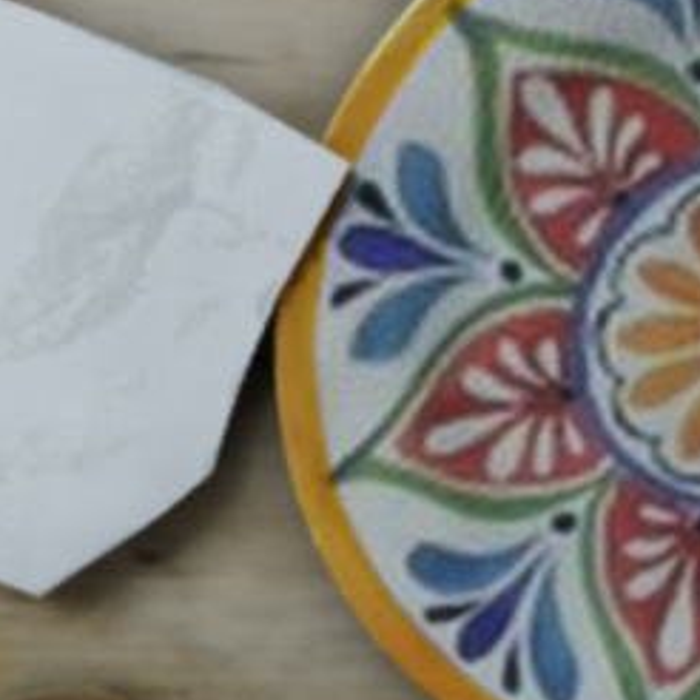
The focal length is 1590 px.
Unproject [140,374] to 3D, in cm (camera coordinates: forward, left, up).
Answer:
(41.6, 5.5, -0.6)

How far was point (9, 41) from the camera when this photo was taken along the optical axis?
403 mm

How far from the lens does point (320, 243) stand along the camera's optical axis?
41.9cm

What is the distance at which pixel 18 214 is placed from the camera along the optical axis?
40.7 centimetres

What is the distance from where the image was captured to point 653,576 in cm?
46.0

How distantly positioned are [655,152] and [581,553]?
0.372 feet

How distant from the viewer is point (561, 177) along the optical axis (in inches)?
17.12

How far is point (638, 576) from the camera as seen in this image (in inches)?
18.06

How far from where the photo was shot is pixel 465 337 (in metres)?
0.438

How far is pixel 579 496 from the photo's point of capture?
0.453 metres

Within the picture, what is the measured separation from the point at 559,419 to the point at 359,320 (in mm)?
66

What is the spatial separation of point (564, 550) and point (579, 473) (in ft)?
0.073

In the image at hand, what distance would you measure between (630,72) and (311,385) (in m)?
0.119

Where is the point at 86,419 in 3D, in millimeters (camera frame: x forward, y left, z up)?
(413, 69, -18)

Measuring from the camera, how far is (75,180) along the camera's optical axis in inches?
16.03

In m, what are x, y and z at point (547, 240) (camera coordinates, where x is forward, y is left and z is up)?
(0.438, -0.053, 0.030)

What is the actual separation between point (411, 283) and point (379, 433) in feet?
0.136
